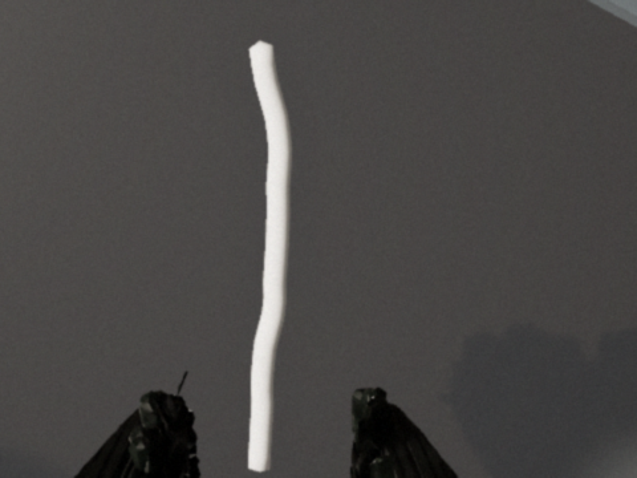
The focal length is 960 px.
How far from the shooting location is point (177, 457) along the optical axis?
90 mm

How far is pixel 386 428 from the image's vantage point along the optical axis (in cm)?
9.0

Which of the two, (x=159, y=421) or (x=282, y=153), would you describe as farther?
(x=282, y=153)

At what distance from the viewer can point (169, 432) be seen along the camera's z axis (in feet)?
0.28

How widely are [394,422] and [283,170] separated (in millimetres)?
40

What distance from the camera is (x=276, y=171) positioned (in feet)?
0.39

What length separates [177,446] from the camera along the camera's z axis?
0.09 meters

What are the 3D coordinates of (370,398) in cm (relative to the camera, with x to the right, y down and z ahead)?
(0.5, 1.5, 9.0)

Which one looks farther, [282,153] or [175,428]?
[282,153]

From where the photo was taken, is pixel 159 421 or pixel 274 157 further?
pixel 274 157

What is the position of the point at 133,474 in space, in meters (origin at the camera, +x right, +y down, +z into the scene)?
(-0.015, 0.019, 0.078)

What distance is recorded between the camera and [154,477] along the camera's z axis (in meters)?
0.08

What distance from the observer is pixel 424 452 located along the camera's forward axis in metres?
0.08

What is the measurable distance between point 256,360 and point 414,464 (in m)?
0.05

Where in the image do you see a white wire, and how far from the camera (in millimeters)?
[272, 298], 122 millimeters

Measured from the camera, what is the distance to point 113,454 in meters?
0.08
